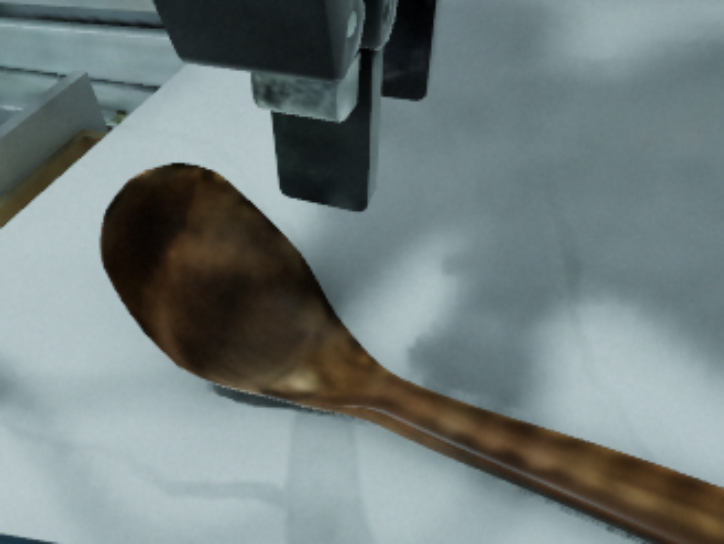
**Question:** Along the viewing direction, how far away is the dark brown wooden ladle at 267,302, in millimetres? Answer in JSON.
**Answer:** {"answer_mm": 252}

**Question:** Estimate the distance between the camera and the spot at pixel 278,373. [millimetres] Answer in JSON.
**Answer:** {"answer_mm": 232}

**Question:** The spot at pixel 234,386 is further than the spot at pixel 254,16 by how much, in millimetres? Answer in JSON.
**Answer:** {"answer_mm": 132}

